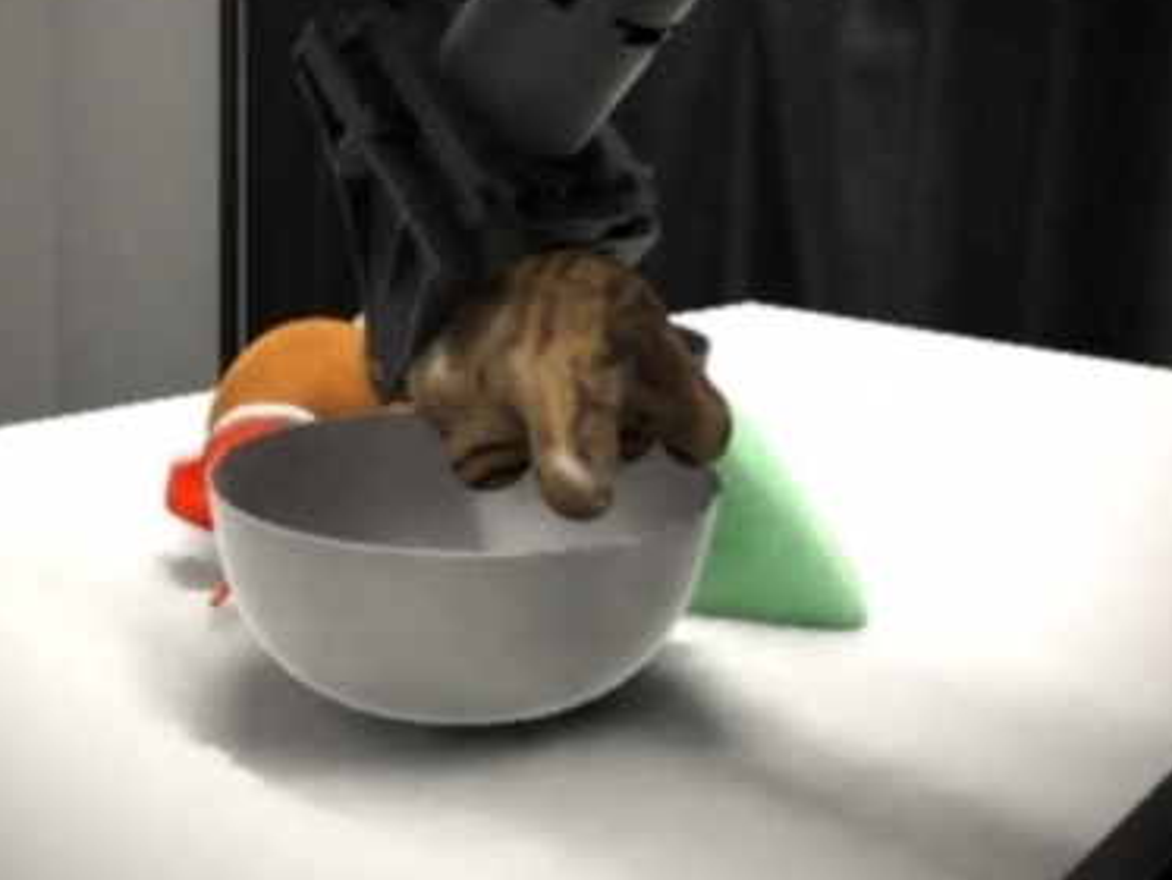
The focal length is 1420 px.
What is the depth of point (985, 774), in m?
0.42
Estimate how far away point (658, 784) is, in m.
0.41
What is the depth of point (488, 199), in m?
0.43
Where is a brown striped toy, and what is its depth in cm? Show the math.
Position in the image: (538, 372)
Endpoints: (452, 467), (671, 321)
Apparent size = √((671 - 452)² + (467 - 321)²) = 263 px
Physical size ≈ 8.5 cm
Distance from the camera = focal length × physical size / apparent size = 1420 × 8.5 / 263 = 45.9 cm
